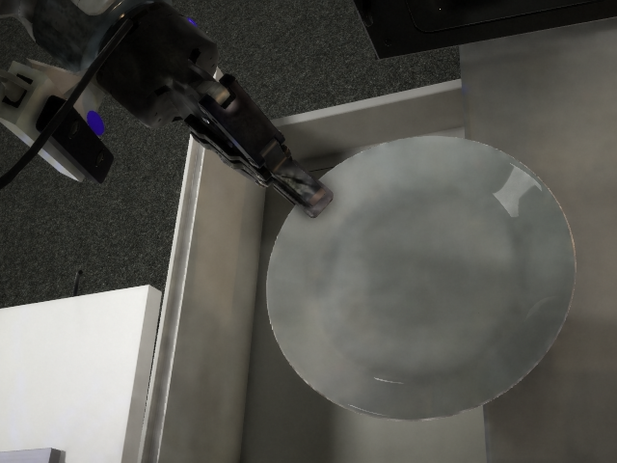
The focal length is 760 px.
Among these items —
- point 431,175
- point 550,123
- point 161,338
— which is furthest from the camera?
point 161,338

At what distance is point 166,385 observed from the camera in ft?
2.15

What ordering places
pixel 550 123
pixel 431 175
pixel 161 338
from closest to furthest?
pixel 431 175 → pixel 550 123 → pixel 161 338

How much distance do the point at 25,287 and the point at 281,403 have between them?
143.7 centimetres

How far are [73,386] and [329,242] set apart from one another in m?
0.43

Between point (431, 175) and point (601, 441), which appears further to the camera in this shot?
point (431, 175)

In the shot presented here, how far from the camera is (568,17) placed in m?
0.58

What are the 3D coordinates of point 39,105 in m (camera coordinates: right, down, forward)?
(-0.162, -0.076, 0.455)

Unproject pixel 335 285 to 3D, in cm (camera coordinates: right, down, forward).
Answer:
(1.7, 3.5, 48.5)

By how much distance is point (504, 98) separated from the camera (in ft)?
1.94

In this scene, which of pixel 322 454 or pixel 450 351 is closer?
pixel 450 351

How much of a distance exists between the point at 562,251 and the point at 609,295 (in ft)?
0.25

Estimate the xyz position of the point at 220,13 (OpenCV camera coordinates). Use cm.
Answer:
(-26.4, -65.5, 226.4)

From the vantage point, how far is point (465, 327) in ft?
1.46

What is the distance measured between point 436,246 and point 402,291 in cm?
3.6

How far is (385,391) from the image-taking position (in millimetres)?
436

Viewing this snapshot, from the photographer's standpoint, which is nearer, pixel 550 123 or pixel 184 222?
pixel 550 123

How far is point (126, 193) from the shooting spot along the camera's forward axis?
6.665 feet

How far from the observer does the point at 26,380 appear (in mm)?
834

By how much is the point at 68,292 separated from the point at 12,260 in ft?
0.84

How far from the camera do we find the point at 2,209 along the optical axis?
7.207ft

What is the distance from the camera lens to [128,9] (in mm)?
499

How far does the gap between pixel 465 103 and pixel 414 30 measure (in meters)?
0.07
